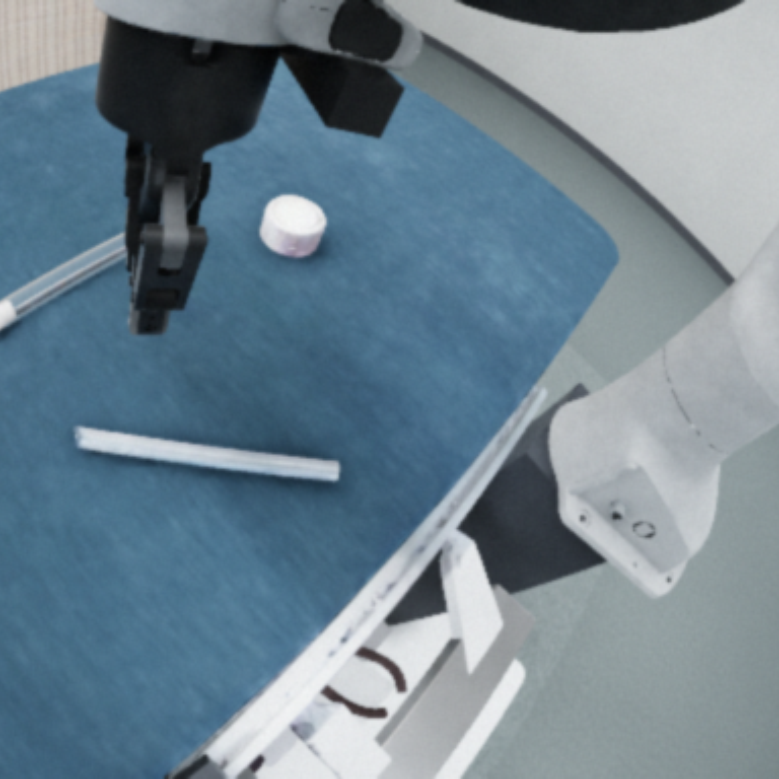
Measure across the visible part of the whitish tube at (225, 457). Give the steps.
True size: about 18.4 cm
Edge pixels: (75, 437), (338, 473)
Apparent size = sqrt((338 - 75)^2 + (473 - 437)^2) = 265 px
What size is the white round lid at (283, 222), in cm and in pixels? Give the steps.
True size: about 5.6 cm
Edge pixels: (263, 216), (320, 235)
Apparent size = sqrt((320 - 263)^2 + (235 - 216)^2) = 60 px
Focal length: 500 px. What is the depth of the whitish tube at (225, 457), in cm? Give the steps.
Depth = focal length * true size / apparent size = 500 * 18.4 / 265 = 34.7 cm
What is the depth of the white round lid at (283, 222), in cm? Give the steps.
Depth = focal length * true size / apparent size = 500 * 5.6 / 60 = 46.7 cm
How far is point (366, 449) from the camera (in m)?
0.384
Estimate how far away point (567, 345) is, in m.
1.715
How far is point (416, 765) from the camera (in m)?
0.300
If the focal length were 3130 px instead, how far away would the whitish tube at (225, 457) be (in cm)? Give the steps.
Depth = focal length * true size / apparent size = 3130 * 18.4 / 265 = 217.3 cm
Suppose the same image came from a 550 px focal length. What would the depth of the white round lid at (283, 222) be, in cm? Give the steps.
Depth = focal length * true size / apparent size = 550 * 5.6 / 60 = 51.3 cm
